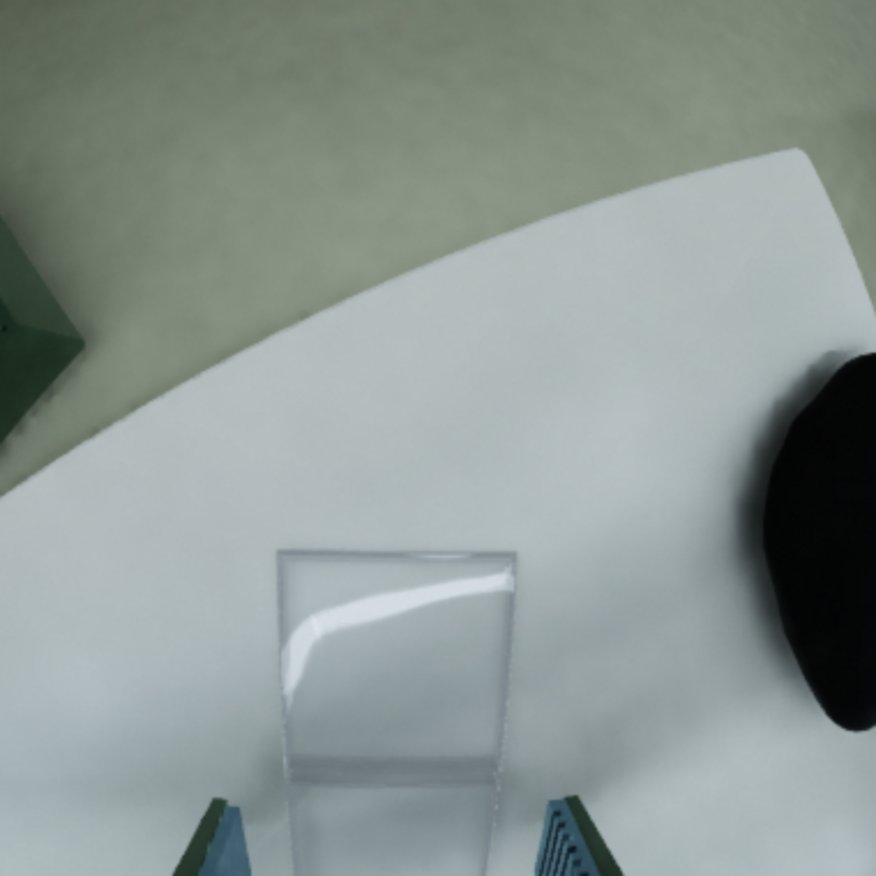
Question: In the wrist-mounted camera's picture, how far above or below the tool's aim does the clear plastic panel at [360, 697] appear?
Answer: Up 3.4 cm

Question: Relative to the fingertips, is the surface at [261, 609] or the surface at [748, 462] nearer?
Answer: The surface at [261, 609]

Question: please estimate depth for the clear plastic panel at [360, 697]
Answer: Roughly 11.6 cm

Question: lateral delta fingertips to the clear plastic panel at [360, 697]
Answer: Left 0.8 cm

